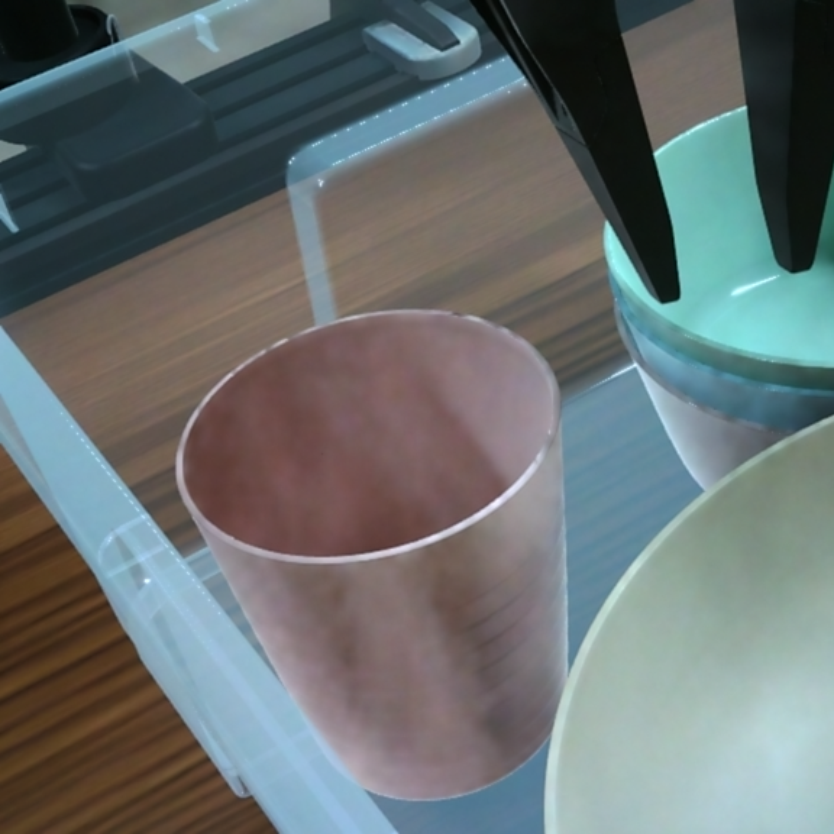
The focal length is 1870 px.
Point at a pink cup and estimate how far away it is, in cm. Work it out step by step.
Location: (416, 510)
Edges: (309, 328), (537, 751)
Apparent span = sqrt((537 - 309)**2 + (751 - 328)**2) = 481 px
Real span ~ 10.1 cm
Distance = focal length * real span / apparent span = 1870 * 10.1 / 481 = 39.3 cm
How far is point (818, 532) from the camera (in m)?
0.380
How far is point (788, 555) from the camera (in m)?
0.377
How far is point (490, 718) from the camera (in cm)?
37.9
